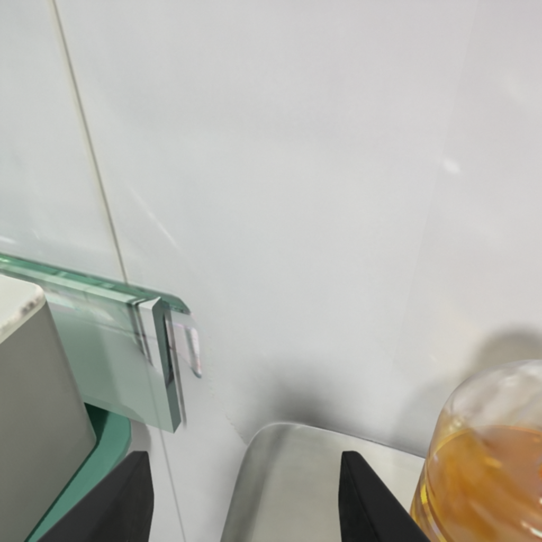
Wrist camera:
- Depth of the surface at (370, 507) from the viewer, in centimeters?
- 6.9 cm or so.
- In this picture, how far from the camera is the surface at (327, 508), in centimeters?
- The camera is 23.5 cm from the surface at (327, 508).
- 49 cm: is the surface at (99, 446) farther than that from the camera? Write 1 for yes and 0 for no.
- 0
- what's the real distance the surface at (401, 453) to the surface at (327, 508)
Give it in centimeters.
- Best guess: 5.4 cm.
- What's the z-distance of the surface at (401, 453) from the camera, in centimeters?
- 26.2 cm from the camera.
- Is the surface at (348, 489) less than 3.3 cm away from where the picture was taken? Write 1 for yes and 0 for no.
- 0
